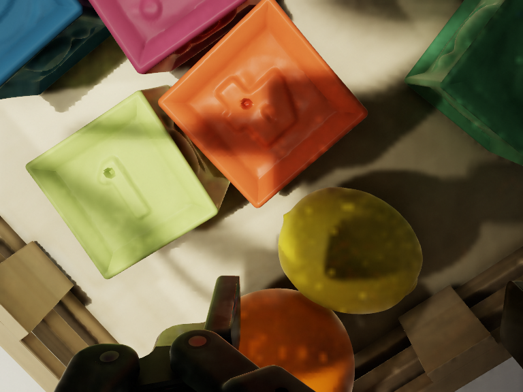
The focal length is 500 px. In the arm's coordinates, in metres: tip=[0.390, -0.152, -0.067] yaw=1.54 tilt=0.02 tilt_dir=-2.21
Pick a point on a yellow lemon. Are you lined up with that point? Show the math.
Yellow lemon: pixel (369, 243)
Spot straight below the gripper: (354, 263)
Error right in the image ≈ 0.006 m
Error up in the image ≈ 0.007 m
Image right, in the arm's axes = (cos(yaw), sin(yaw)) = (cos(1.54), sin(1.54)) = (0.031, 1.000)
Image up, in the arm's axes = (-sin(yaw), cos(yaw)) = (-1.000, 0.031)
Move = error right × image right + error up × image up = 0.006 × (0.031, 1.000) + 0.007 × (-1.000, 0.031) = (-0.007, 0.006) m
New position = tip + move = (0.390, -0.152) + (-0.007, 0.006) = (0.383, -0.146) m
Distance to move = √((-0.007)² + 0.006²) = 0.009 m
Lined up (within 0.02 m)? 0.009 < 0.02, so yes
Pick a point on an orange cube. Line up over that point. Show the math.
Orange cube: pixel (287, 121)
Spot straight below the gripper: (354, 263)
Error right in the image ≈ -0.027 m
Error up in the image ≈ 0.053 m
Image right, in the arm's axes = (cos(yaw), sin(yaw)) = (cos(1.54), sin(1.54)) = (0.031, 1.000)
Image up, in the arm's axes = (-sin(yaw), cos(yaw)) = (-1.000, 0.031)
Move = error right × image right + error up × image up = -0.027 × (0.031, 1.000) + 0.053 × (-1.000, 0.031) = (-0.054, -0.025) m
New position = tip + move = (0.390, -0.152) + (-0.054, -0.025) = (0.336, -0.177) m
Distance to move = √((-0.054)² + (-0.025)²) = 0.060 m
Lined up before the move (within 0.02 m)? 0.060 ≥ 0.02, so no
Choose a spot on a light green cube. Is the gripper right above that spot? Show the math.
Light green cube: pixel (133, 211)
Spot straight below the gripper: (354, 263)
Error right in the image ≈ -0.085 m
Error up in the image ≈ 0.018 m
Image right, in the arm's axes = (cos(yaw), sin(yaw)) = (cos(1.54), sin(1.54)) = (0.031, 1.000)
Image up, in the arm's axes = (-sin(yaw), cos(yaw)) = (-1.000, 0.031)
Move = error right × image right + error up × image up = -0.085 × (0.031, 1.000) + 0.018 × (-1.000, 0.031) = (-0.021, -0.084) m
New position = tip + move = (0.390, -0.152) + (-0.021, -0.084) = (0.369, -0.236) m
Distance to move = √((-0.021)² + (-0.084)²) = 0.087 m
Lined up (within 0.02 m)? 0.087 ≥ 0.02, so no
